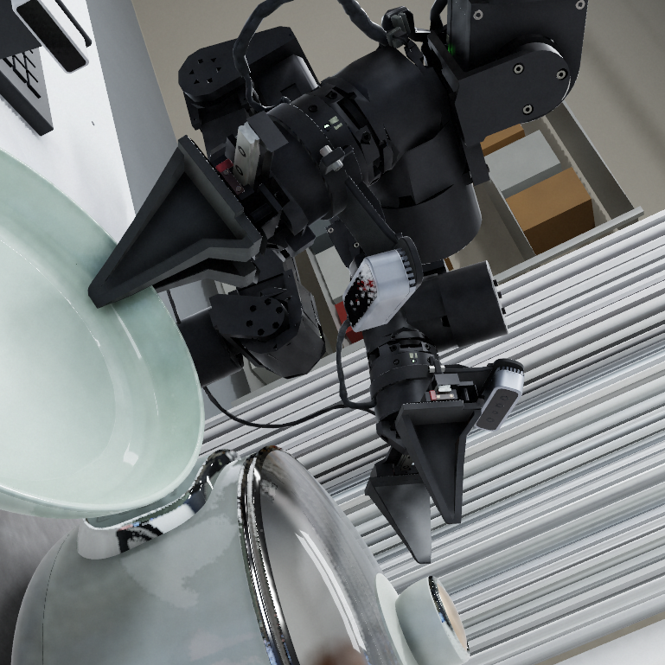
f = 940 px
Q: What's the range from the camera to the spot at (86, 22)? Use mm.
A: 1120 millimetres
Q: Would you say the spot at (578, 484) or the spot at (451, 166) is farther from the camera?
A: the spot at (578, 484)
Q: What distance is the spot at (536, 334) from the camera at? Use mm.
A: 1863 millimetres
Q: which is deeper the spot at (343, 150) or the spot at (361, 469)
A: the spot at (361, 469)
